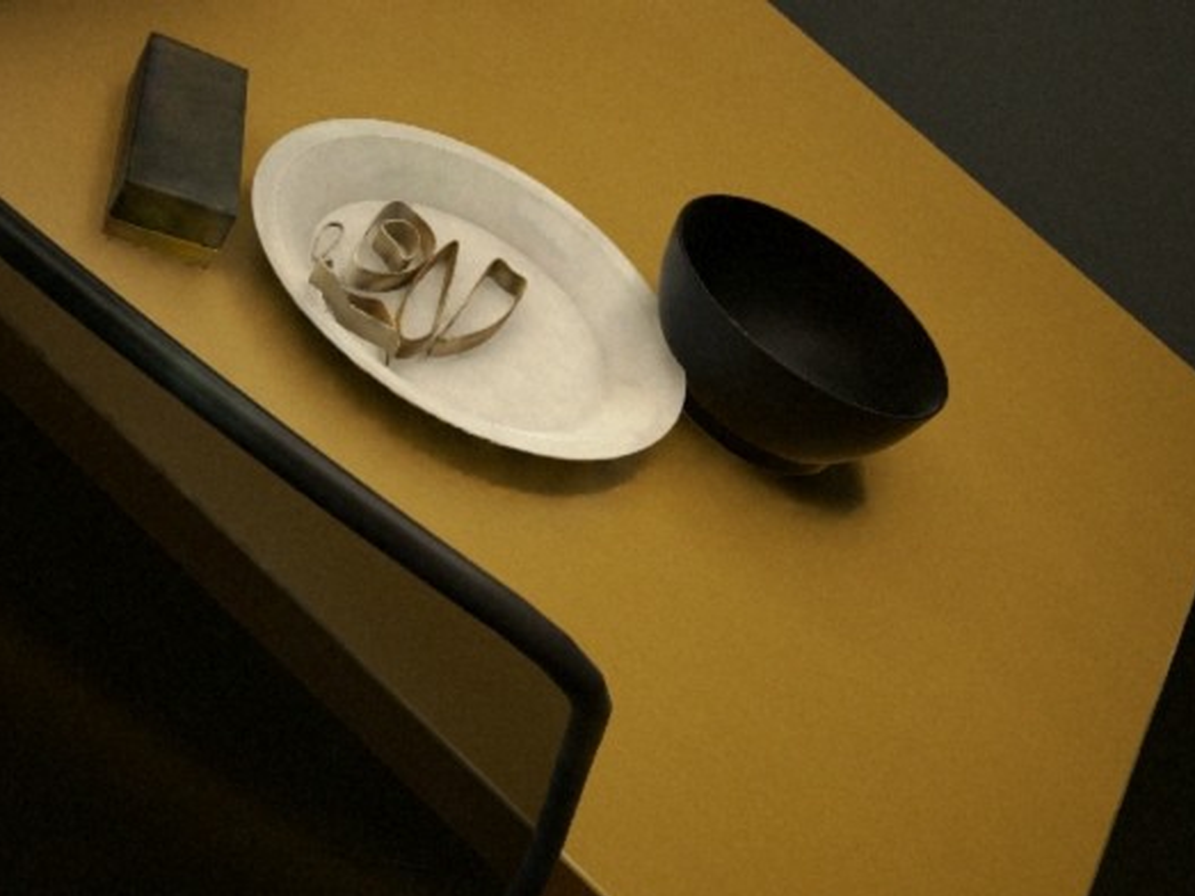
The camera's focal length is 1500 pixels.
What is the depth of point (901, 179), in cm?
118.6
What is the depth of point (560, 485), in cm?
68.6
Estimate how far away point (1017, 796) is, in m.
0.714
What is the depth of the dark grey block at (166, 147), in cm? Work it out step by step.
True span ≈ 5.8 cm
Edges: (118, 139), (241, 161)
Apparent span = sqrt((241 - 118)^2 + (161 - 139)^2) = 125 px
Depth = focal length * true span / apparent span = 1500 * 5.8 / 125 = 69.6 cm
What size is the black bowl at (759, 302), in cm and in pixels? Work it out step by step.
True span ≈ 15.5 cm
Edges: (669, 233), (886, 450)
Apparent span = sqrt((886 - 669)^2 + (450 - 233)^2) = 307 px
